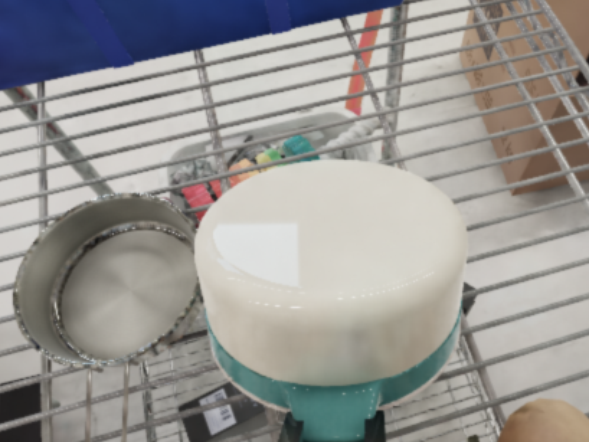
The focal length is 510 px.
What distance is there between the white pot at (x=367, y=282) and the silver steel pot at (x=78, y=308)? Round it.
19 cm

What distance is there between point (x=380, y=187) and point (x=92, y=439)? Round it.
19 cm

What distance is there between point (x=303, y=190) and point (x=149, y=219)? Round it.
12 cm

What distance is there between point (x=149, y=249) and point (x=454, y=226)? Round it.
19 cm

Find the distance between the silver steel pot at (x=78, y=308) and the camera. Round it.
31 cm

